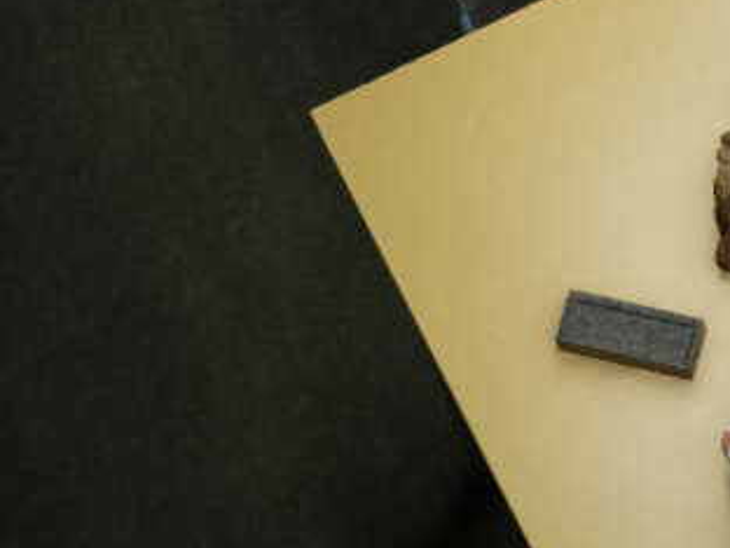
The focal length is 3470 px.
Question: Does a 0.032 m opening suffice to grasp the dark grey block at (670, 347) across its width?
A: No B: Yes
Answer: A

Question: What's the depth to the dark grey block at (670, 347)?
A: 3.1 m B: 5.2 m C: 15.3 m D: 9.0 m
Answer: A

